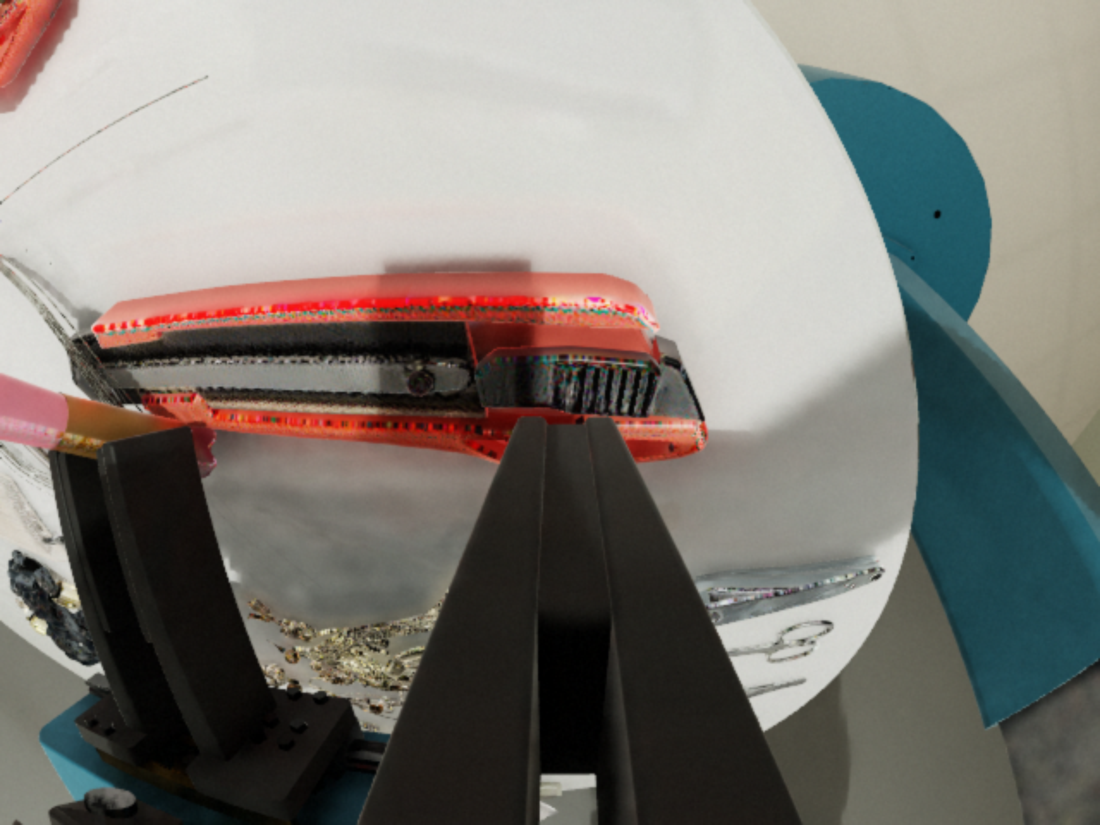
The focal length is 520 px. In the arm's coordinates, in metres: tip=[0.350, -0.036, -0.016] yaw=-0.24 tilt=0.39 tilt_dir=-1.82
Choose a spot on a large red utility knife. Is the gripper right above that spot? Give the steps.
Large red utility knife: pixel (287, 356)
Where the gripper would land: (564, 402)
Error right in the picture ≈ -0.054 m
Error up in the picture ≈ 0.007 m
Picture right, in the arm's axes = (cos(yaw), sin(yaw)) = (cos(-0.24), sin(-0.24)) = (0.971, -0.238)
Picture up, in the arm's axes = (-sin(yaw), cos(yaw)) = (0.238, 0.971)
Move = error right * picture right + error up * picture up = -0.054 * (0.971, -0.238) + 0.007 * (0.238, 0.971) = (-0.051, 0.020) m
Goal = tip + move = (0.350, -0.036) + (-0.051, 0.020) = (0.299, -0.016) m
Length of the move = sqrt((-0.051)^2 + 0.020^2) = 0.055 m
Lined up (within 0.02 m)? 0.055 >= 0.02, so no
